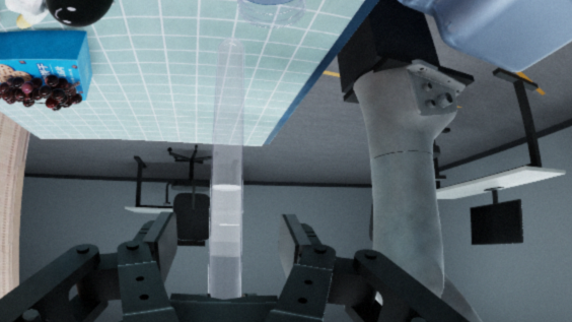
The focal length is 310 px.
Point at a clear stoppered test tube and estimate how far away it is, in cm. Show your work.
Position in the image: (225, 183)
Opposite edges: (211, 167), (243, 168)
Size in pixels = sqrt((243 - 211)**2 + (168 - 167)**2) = 32 px
Actual size ~ 1.8 cm
Depth = focal length * actual size / size in pixels = 310 * 1.8 / 32 = 17.4 cm
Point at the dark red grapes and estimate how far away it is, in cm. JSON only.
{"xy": [4, 90], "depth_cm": 35.8}
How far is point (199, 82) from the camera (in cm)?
53.7
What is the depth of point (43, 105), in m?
0.594
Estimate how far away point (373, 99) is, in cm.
46.9
